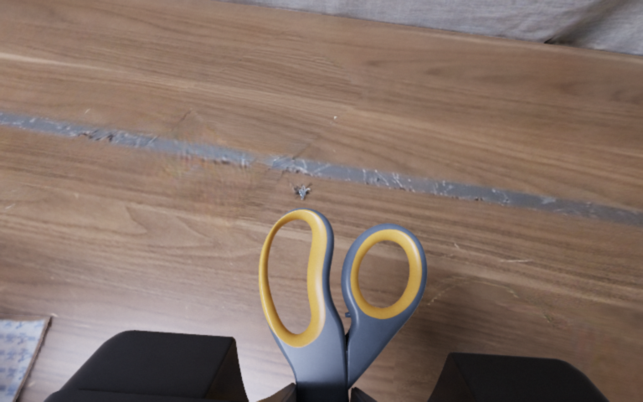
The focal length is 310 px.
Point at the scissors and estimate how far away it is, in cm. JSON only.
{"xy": [327, 376], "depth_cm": 13.7}
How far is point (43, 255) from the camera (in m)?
0.298
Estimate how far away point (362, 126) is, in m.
0.364
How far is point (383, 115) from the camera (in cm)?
37.1
